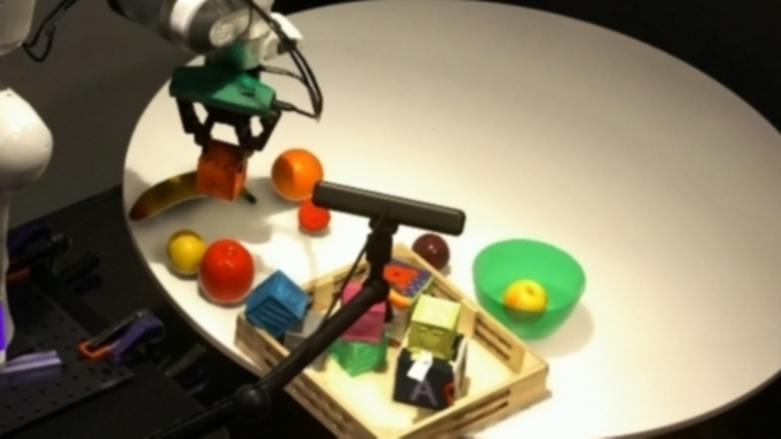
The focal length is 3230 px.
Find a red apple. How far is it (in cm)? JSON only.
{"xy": [220, 270], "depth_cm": 424.0}
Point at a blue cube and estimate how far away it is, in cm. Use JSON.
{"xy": [283, 307], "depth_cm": 413.9}
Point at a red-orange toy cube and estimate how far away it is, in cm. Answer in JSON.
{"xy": [213, 177], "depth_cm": 427.4}
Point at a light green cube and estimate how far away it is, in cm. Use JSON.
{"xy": [436, 338], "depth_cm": 409.6}
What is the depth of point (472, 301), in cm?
426.0
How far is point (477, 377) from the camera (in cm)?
421.4
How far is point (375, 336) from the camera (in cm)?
416.0
